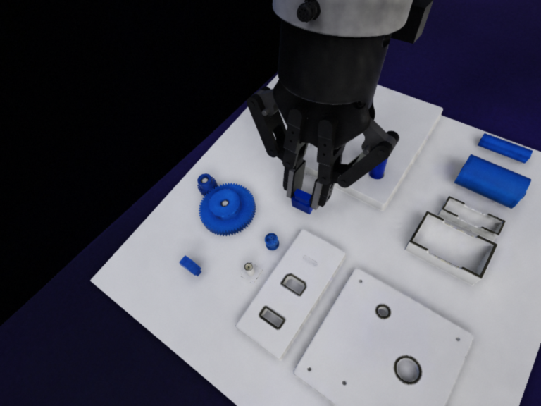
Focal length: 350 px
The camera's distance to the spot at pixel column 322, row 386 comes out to 29.1 cm.
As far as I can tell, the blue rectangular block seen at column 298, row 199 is 34.9 cm from the camera.
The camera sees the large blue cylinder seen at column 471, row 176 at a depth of 35.1 cm.
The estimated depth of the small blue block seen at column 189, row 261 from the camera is 34.2 cm.
